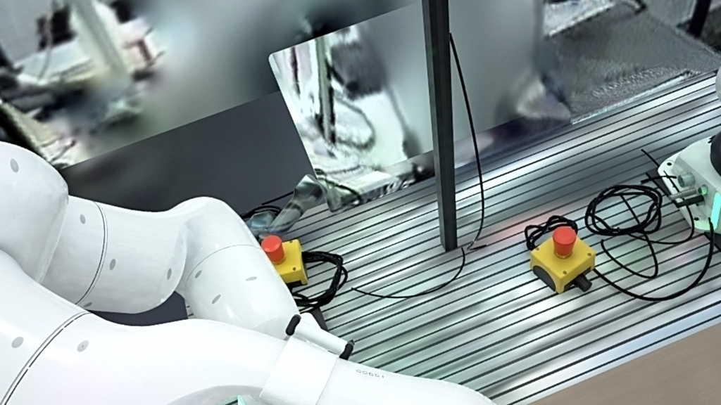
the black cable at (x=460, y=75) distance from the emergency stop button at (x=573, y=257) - 43 centimeters.
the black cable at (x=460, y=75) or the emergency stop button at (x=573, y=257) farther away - The emergency stop button.
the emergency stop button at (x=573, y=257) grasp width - 10 centimeters.
